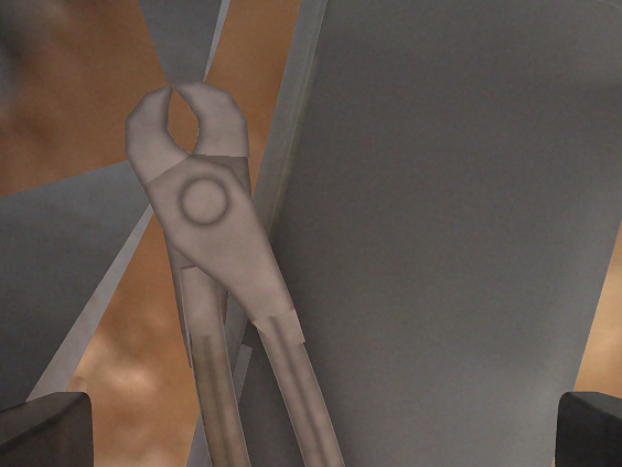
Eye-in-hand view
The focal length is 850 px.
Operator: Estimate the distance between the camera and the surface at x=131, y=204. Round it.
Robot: ~137cm
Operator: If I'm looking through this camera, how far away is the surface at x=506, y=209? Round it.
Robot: ~22cm
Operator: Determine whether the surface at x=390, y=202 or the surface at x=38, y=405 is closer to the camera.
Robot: the surface at x=38, y=405
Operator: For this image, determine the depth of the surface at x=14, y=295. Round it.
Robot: ~52cm
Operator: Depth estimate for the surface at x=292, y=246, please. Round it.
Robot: ~21cm
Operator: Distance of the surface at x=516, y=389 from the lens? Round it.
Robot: ~22cm
